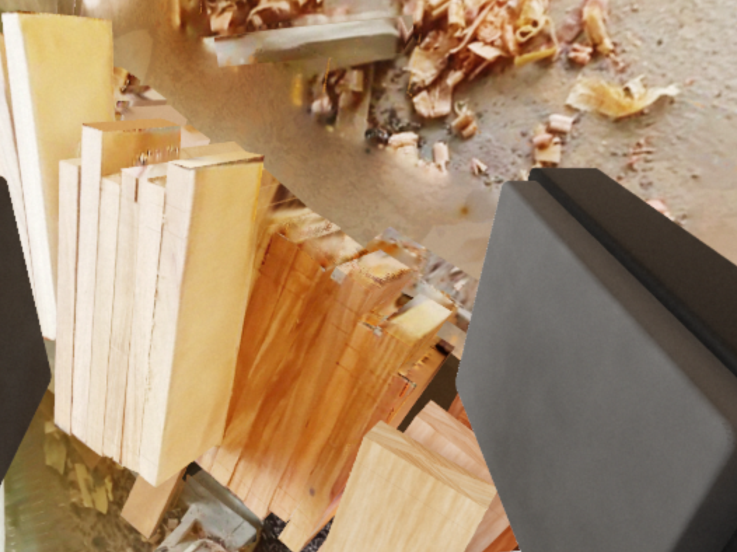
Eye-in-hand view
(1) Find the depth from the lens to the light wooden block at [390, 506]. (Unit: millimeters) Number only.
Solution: 355
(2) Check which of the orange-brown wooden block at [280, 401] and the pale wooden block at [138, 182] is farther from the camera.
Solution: orange-brown wooden block
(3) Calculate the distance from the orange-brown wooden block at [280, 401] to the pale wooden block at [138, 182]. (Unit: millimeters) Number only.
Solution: 197
